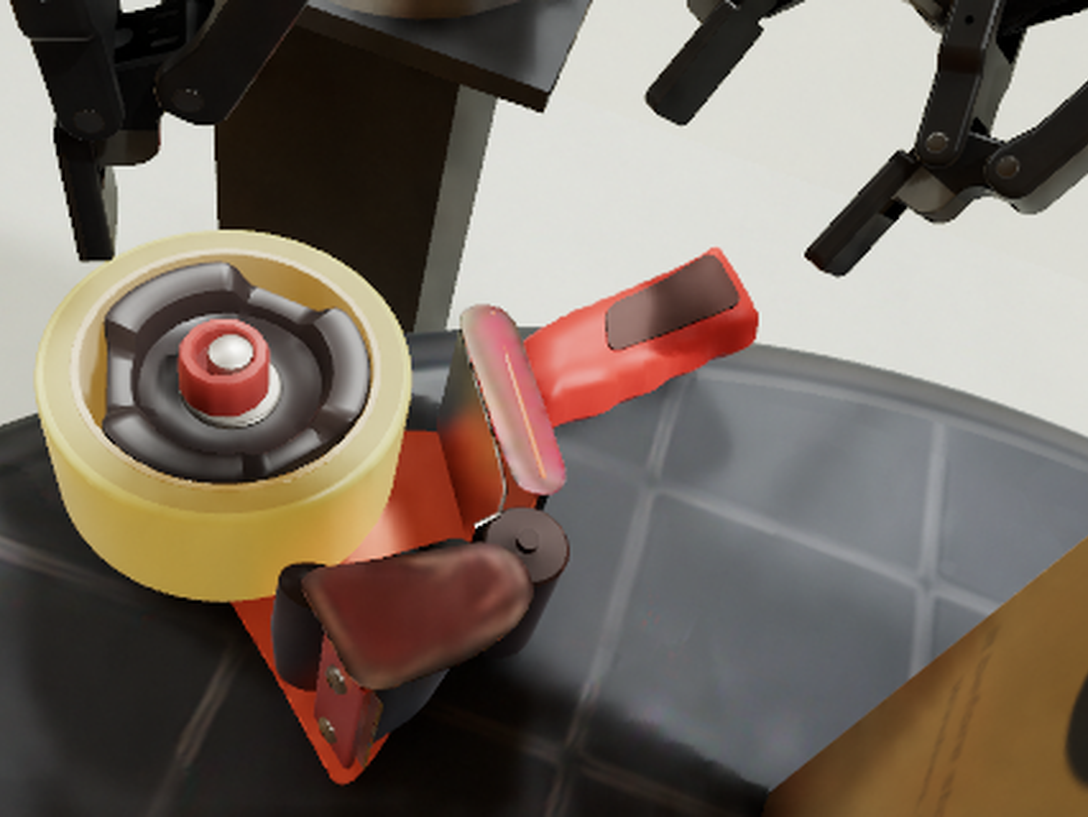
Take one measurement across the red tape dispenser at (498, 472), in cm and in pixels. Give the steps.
True span ≈ 18.1 cm
Endpoints: (298, 722), (659, 273)
Apparent span = sqrt((659 - 298)^2 + (722 - 273)^2) = 576 px
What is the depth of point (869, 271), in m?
1.494
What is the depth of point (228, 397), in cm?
28.9
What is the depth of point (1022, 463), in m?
0.421
